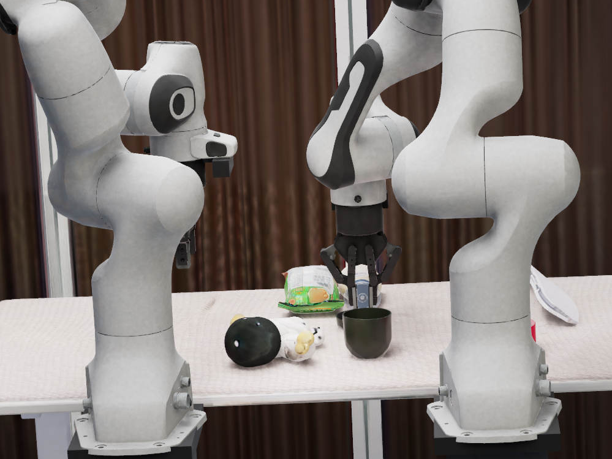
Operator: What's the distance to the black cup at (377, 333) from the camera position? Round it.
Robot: Seen from the camera, the black cup at (377, 333) lies at a depth of 4.1 meters.
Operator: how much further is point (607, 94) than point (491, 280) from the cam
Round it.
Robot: Along the optical axis, point (607, 94) is offset behind point (491, 280) by 1.1 meters.
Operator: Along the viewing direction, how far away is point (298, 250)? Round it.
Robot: Along the camera's viewing axis, point (298, 250) is 4.8 meters out.
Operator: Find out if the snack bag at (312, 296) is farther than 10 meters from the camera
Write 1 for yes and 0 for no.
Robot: 0
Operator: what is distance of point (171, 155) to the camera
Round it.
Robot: Measured from the camera, point (171, 155) is 4.1 meters away.
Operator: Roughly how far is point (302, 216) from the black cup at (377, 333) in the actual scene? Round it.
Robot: The actual distance between point (302, 216) and the black cup at (377, 333) is close to 0.7 meters.
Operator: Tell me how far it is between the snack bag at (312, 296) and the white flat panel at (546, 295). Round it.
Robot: The snack bag at (312, 296) and the white flat panel at (546, 295) are 0.4 meters apart.
